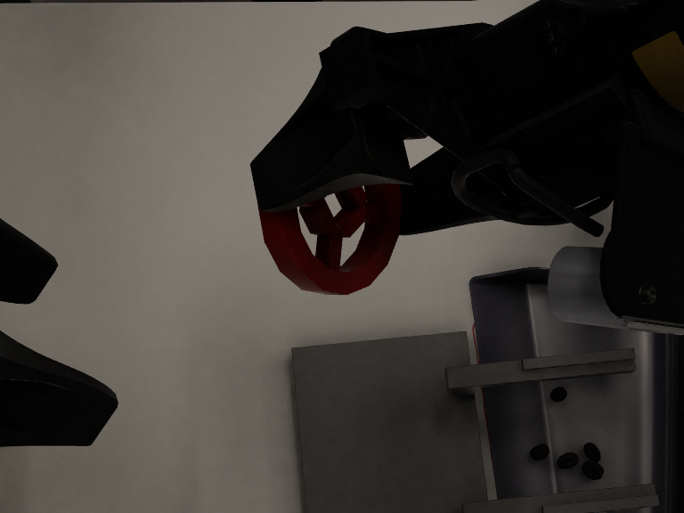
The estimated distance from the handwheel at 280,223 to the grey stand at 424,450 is 0.245 m.
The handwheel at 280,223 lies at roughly 0.465 m from the camera.
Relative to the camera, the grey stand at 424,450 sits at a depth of 0.669 m.
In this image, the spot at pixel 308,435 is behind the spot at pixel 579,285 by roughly 0.281 m.
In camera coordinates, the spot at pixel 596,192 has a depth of 0.423 m.
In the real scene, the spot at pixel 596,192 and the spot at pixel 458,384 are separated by 0.240 m, point to point.
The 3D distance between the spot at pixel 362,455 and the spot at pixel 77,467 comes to 0.157 m.
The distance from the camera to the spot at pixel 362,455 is 0.667 m.
